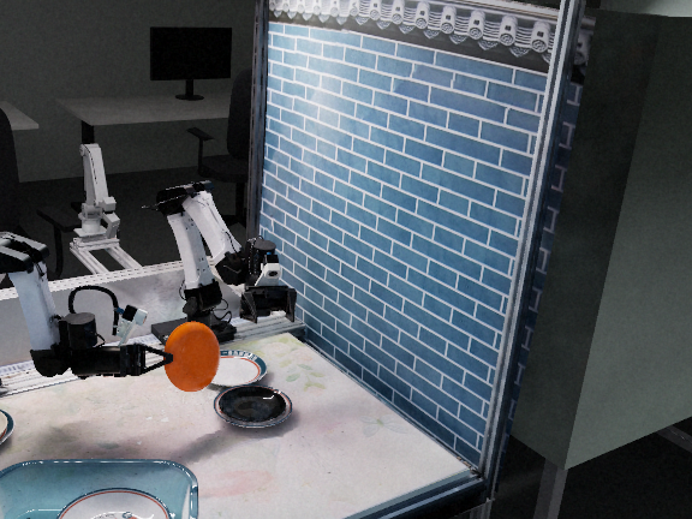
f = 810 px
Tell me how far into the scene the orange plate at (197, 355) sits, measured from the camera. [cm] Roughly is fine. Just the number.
173
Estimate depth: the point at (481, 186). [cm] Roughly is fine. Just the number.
164
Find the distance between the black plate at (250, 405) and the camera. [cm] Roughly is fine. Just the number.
183
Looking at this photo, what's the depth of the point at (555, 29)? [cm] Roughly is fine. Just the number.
144
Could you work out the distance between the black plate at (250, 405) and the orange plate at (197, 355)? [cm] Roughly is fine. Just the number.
19
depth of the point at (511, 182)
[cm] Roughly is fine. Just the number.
158
